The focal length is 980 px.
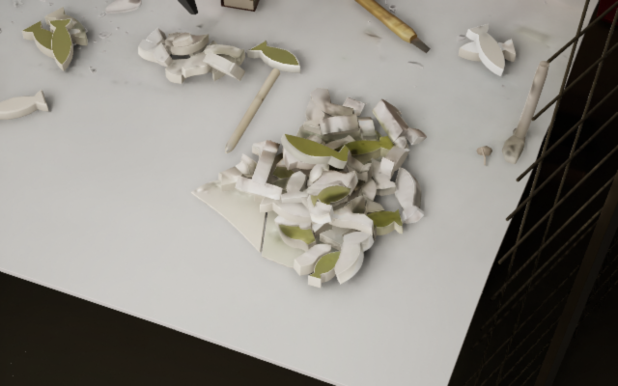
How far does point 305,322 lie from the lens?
2.713 ft

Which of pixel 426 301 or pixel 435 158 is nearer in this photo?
pixel 426 301

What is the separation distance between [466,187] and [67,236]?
37.1cm

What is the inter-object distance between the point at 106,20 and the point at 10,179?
0.770 feet

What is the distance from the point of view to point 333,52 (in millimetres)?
1039

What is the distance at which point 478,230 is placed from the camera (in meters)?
0.891

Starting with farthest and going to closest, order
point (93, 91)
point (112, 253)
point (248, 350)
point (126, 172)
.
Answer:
point (93, 91) > point (126, 172) > point (112, 253) > point (248, 350)

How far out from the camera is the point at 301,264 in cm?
84.3

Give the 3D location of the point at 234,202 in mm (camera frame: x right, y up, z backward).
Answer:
(-69, -8, -906)

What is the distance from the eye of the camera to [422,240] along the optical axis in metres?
0.883

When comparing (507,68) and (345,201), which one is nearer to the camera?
(345,201)

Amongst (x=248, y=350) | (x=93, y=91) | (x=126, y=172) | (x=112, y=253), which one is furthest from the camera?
(x=93, y=91)

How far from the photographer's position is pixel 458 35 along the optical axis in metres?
1.059

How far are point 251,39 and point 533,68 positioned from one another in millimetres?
300

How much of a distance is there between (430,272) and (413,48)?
29.0 cm

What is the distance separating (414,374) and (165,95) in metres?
0.394

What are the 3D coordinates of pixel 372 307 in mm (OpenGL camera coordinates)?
(54, -98, -837)

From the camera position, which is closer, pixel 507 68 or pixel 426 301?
pixel 426 301

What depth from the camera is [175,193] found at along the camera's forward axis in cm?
91.5

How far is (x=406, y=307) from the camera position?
2.748 feet

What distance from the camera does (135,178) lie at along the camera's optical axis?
927mm

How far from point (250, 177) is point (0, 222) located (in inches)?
9.09

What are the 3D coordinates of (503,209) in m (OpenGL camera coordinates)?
(0.180, -0.016, -0.906)
